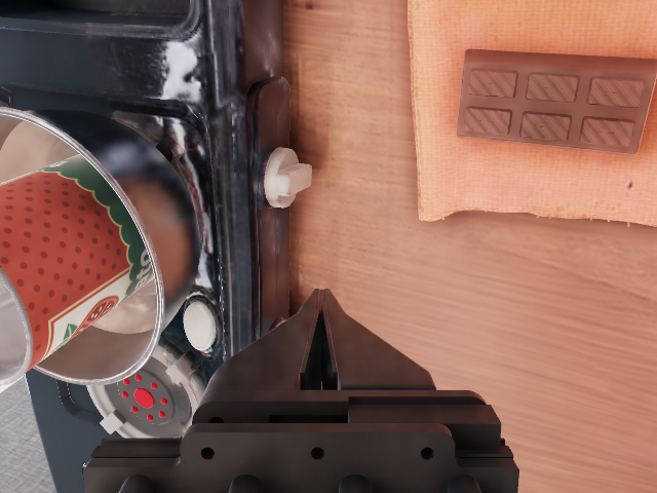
From the viewpoint of this photo, the brown chocolate bar located at (580, 102) is 204 mm away.
Along the camera's viewing axis, point (334, 435) is 105 mm out.
Measured in 3D, the distance from point (334, 435) to the brown chocolate bar located at (580, 102) is 157 mm.
distance from point (177, 331) to point (375, 115) is roughly 146 mm
In this image, the depth of point (518, 138) is roughly 216 mm.
The range from the camera to point (237, 161) is 239 mm.
The camera is separated from point (552, 357) by 269 mm.
